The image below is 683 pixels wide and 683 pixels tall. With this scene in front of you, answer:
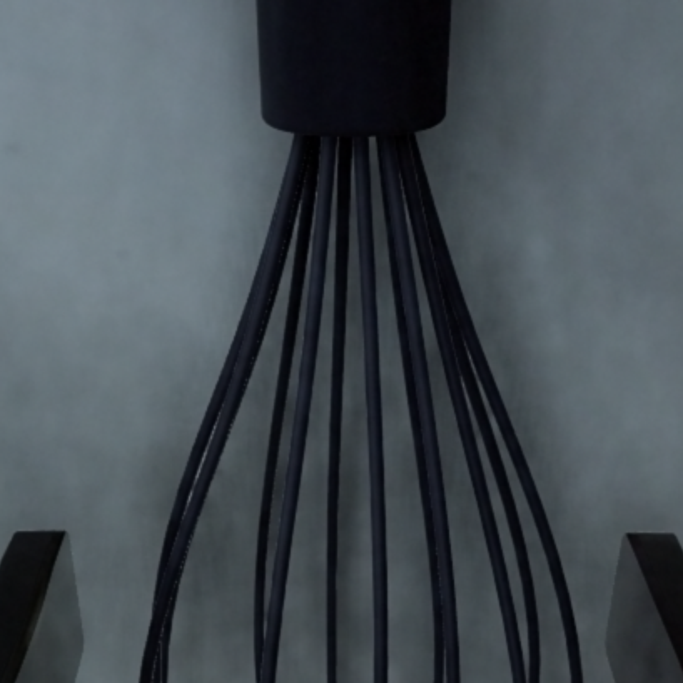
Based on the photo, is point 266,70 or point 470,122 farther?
point 470,122

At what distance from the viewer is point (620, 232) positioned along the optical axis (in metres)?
0.15

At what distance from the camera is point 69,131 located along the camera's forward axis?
0.15 meters

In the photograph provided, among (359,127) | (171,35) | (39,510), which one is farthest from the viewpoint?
(39,510)

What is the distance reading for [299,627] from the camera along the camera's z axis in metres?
0.18

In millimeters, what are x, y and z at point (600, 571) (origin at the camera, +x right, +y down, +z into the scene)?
(42, 37, 173)

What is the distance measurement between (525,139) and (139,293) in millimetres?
59

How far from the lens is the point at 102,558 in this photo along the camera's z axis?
0.586 feet

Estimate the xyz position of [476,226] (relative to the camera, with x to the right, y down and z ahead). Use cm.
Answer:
(1.9, -1.6, 15.0)

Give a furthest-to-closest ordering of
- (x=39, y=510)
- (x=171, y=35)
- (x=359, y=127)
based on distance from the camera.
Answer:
(x=39, y=510) > (x=171, y=35) > (x=359, y=127)

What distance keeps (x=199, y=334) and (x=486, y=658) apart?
0.246ft

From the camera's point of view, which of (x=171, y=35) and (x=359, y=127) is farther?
(x=171, y=35)

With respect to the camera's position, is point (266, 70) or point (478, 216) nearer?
point (266, 70)

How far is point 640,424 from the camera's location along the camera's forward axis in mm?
161

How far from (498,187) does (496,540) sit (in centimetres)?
4.8

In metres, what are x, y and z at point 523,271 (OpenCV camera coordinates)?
(0.026, -0.010, 0.152)

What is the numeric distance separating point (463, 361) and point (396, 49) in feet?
0.15

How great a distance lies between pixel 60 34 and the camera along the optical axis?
143 mm

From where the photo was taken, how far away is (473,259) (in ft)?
0.50

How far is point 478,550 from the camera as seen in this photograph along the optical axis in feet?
0.57

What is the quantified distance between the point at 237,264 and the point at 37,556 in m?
0.05

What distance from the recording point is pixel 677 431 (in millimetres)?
161

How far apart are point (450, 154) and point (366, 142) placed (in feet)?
0.09
